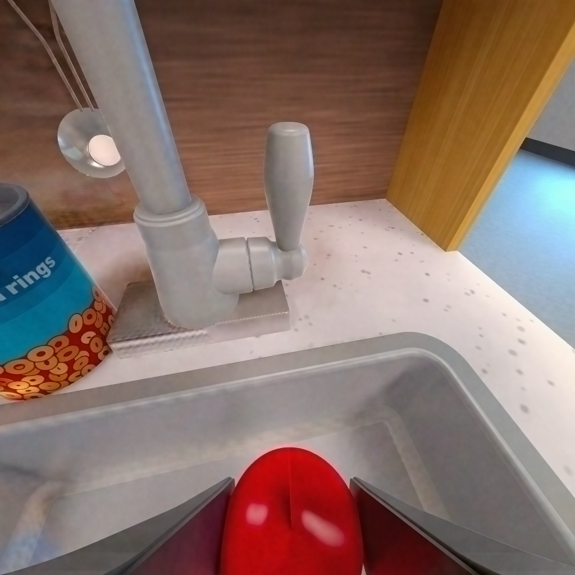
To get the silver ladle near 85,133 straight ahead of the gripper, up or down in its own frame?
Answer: up
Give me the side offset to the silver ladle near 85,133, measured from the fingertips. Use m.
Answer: left by 0.134 metres
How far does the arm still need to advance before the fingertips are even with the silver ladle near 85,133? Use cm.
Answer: ~10.7 centimetres
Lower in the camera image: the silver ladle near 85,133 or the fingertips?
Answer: the fingertips
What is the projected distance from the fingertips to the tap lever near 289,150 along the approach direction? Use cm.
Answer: ~2.7 centimetres
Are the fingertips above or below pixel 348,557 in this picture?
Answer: above
